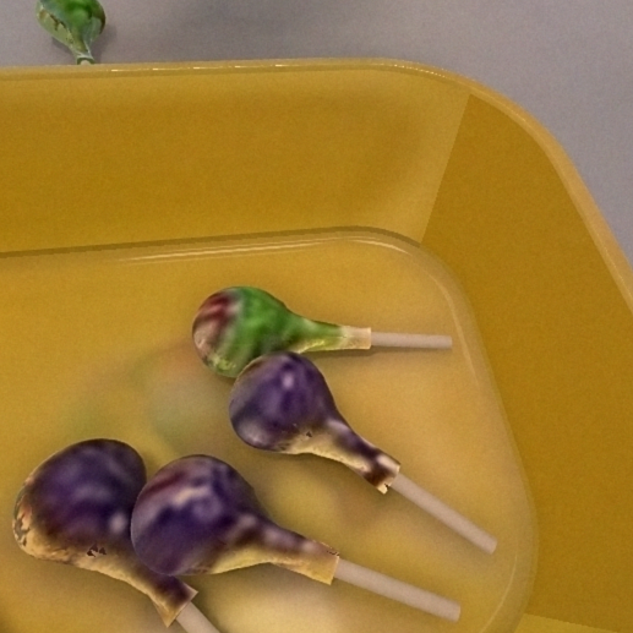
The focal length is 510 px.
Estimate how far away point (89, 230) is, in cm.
17.3
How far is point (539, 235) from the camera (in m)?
0.14
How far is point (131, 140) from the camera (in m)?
0.15
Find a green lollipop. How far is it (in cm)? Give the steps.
Pixel: (71, 18)
Endpoints: (56, 38), (97, 0)
Size in pixels = sqrt((97 - 56)^2 + (38 - 0)^2) = 56 px
Actual size ≈ 2.8 cm
Depth = focal length * actual size / size in pixels = 510 * 2.8 / 56 = 25.5 cm
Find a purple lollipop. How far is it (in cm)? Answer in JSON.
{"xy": [81, 501], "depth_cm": 11.4}
